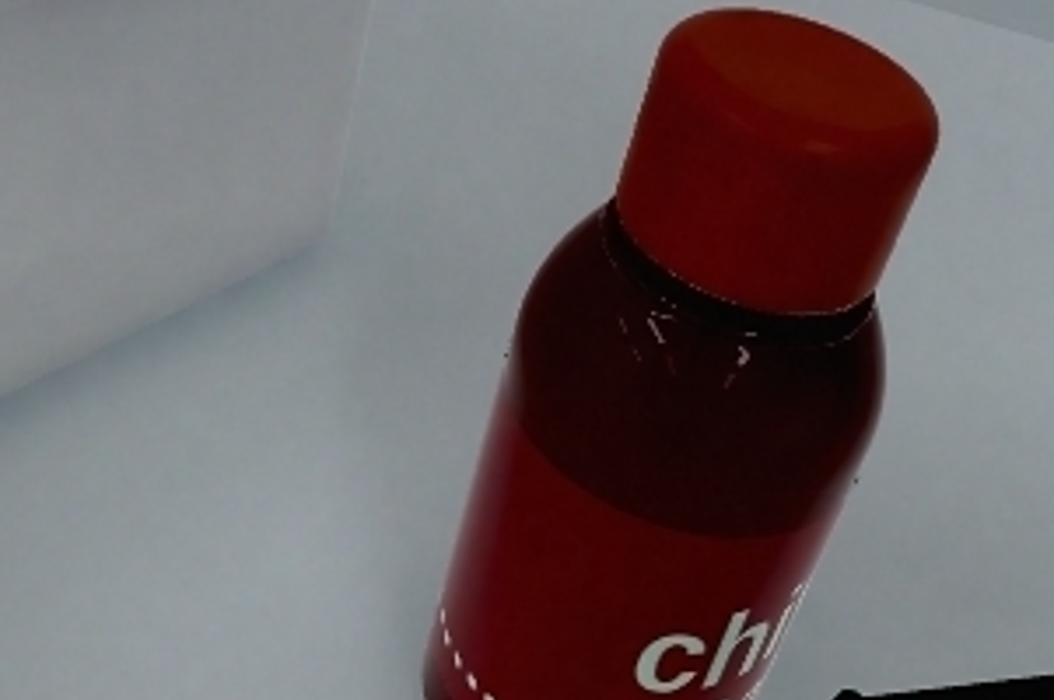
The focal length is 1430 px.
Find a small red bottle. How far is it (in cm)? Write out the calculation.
Position in the image: (625, 568)
Endpoints: (473, 471), (801, 595)
Size in pixels = √((801 - 473)² + (595 - 471)²) = 351 px
Physical size ≈ 4.1 cm
Depth = focal length × physical size / size in pixels = 1430 × 4.1 / 351 = 16.7 cm
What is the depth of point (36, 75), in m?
0.18
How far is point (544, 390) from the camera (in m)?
0.15
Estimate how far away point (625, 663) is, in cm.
16.0
